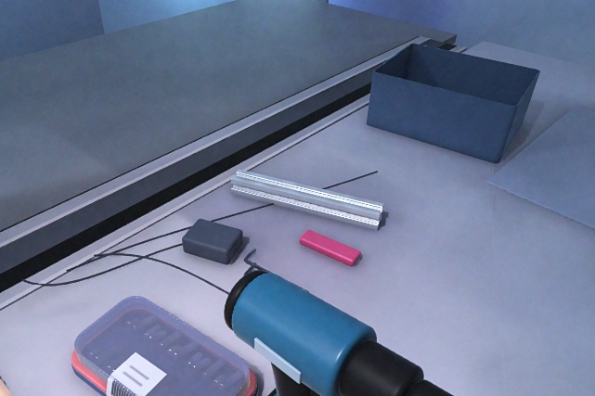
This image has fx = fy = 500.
width check, the charger vs 7.8 centimetres: is it wider No.
Tell me the actual length of the charger. A rough figure will do. Spell it out. Eight centimetres.
Which is farther out, the profile or the charger? The profile.
Tell me the distance between the charger at (211,239) and the profile at (280,196). A rough figure will do. Spell it out. Fifteen centimetres.
